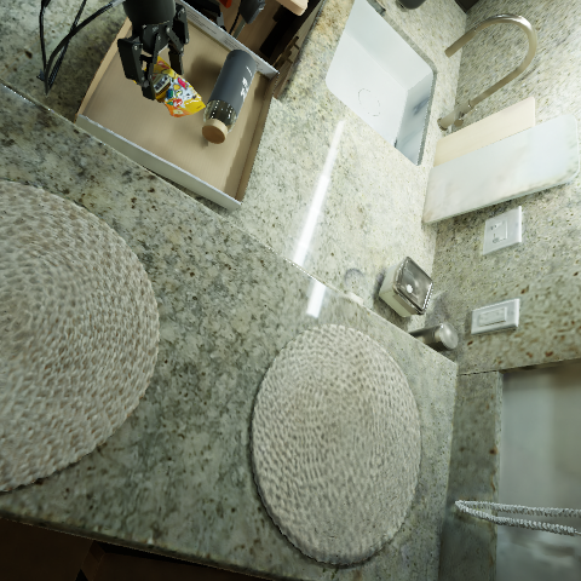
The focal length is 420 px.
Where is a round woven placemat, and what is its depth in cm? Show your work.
Location: (335, 386)
Edges: (335, 324), (335, 563)
Apparent size = 563 - 324 = 239 px
Actual size ~ 39.5 cm
Distance from the camera = focal length * actual size / apparent size = 420 * 39.5 / 239 = 69.4 cm
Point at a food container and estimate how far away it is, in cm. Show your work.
Location: (418, 286)
Edges: (388, 270), (426, 308)
Apparent size = sqrt((426 - 388)**2 + (308 - 270)**2) = 54 px
Actual size ~ 13.5 cm
Distance from the camera = focal length * actual size / apparent size = 420 * 13.5 / 54 = 105.0 cm
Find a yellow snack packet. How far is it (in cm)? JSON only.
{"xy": [178, 101], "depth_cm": 73.2}
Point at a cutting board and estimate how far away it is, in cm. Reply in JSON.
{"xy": [533, 162], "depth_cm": 106.8}
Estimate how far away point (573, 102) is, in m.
1.09
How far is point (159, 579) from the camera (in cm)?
79.5
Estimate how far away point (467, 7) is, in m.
1.86
